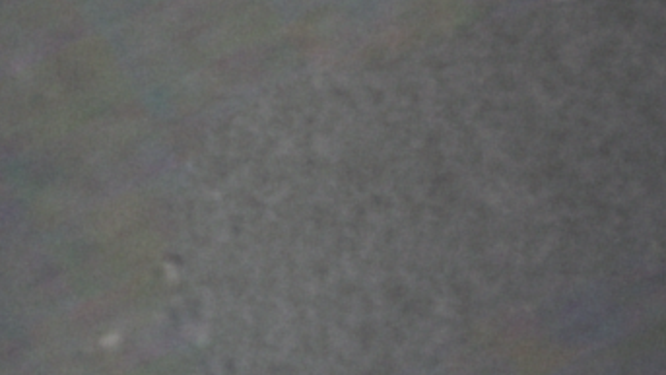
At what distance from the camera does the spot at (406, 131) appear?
0.638m from the camera.
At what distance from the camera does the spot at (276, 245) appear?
0.682m from the camera.
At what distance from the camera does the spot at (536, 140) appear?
0.606m from the camera.
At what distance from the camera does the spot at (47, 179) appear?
0.756m from the camera.
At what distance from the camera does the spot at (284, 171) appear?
0.676m from the camera.
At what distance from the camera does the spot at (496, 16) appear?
0.609m from the camera.
